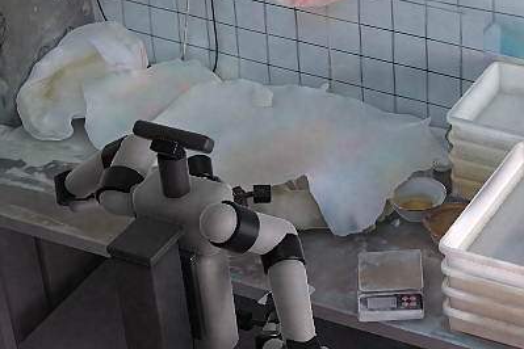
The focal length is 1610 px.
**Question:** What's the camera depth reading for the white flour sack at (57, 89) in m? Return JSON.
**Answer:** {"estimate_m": 4.49}

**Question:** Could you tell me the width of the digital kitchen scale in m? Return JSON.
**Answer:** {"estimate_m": 0.15}

